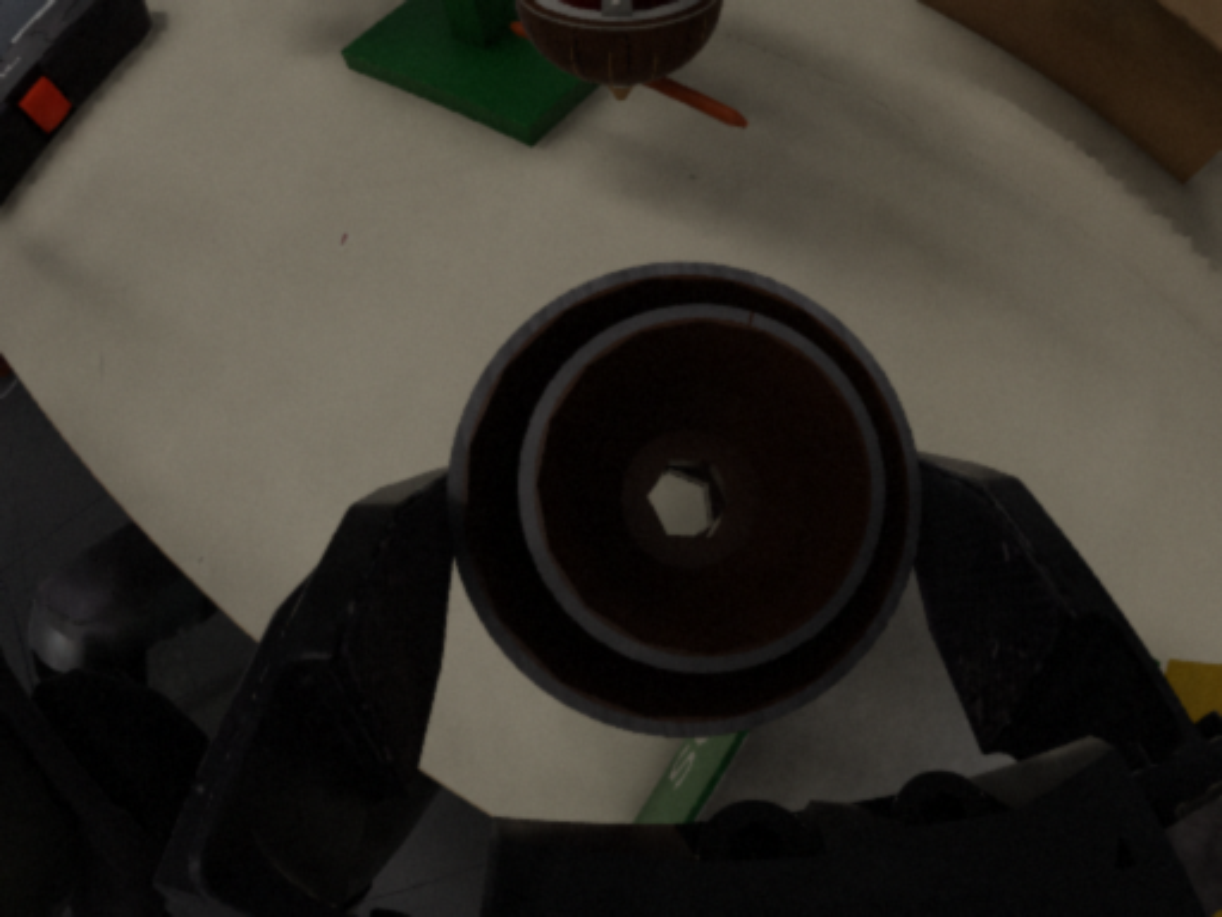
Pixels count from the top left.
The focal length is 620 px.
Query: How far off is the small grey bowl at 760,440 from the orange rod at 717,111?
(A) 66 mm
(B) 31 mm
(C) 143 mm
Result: (C)
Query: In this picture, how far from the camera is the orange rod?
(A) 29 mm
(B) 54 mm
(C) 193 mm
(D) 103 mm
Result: (C)
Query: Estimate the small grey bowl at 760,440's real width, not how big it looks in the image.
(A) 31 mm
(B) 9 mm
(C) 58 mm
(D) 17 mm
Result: (C)
